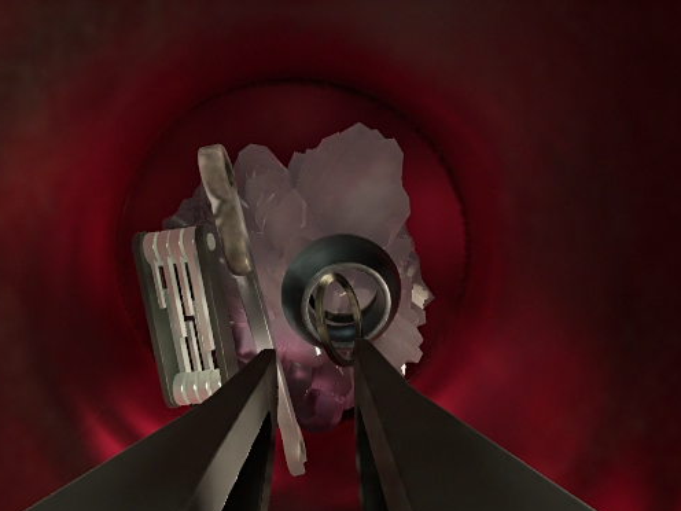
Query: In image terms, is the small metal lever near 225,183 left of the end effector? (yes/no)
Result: yes
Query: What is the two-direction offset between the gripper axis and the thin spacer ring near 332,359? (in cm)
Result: right by 0.4 centimetres / down by 2.8 centimetres
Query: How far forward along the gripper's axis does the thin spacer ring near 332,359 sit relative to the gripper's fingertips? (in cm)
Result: 3.8 centimetres
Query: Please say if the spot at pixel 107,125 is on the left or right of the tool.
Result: left
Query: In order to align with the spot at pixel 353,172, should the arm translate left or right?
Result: right
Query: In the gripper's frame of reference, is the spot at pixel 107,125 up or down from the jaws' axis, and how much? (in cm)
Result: up by 3.8 centimetres
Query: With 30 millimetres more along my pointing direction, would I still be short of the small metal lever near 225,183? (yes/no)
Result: yes
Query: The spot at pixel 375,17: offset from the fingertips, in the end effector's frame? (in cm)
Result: right by 1.5 centimetres / up by 7.0 centimetres / forward by 5.1 centimetres
